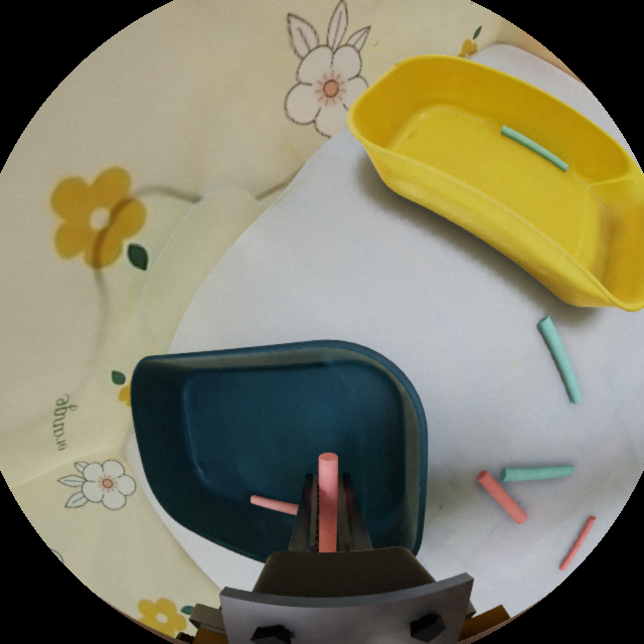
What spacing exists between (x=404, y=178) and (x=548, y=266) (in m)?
0.109

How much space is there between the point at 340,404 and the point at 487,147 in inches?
10.11

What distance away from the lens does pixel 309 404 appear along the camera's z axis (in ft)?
0.584

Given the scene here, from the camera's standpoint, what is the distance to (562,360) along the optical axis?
0.110 meters

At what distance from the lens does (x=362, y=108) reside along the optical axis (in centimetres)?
12.9

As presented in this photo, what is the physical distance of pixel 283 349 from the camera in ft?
0.395

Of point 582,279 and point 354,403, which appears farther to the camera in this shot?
point 354,403

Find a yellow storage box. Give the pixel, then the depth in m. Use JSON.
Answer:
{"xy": [441, 150], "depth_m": 0.159}

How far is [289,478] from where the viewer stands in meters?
0.177

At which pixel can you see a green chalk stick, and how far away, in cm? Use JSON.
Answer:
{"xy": [570, 375], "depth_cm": 10.6}

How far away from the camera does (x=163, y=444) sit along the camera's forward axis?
0.624 ft

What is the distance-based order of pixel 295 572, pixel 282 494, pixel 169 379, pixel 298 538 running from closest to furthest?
1. pixel 295 572
2. pixel 298 538
3. pixel 282 494
4. pixel 169 379

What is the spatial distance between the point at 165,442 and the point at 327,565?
0.821 ft

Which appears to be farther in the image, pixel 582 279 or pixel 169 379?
pixel 169 379

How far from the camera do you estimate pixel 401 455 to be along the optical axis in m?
0.149

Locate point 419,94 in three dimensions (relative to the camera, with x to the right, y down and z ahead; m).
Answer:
(0.093, -0.218, 0.147)

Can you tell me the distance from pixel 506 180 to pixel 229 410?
31.7 cm

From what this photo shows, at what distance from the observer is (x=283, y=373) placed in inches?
7.39

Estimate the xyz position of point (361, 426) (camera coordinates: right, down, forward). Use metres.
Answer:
(0.029, 0.075, 0.163)

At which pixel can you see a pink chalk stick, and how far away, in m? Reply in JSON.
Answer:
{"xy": [493, 486], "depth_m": 0.117}
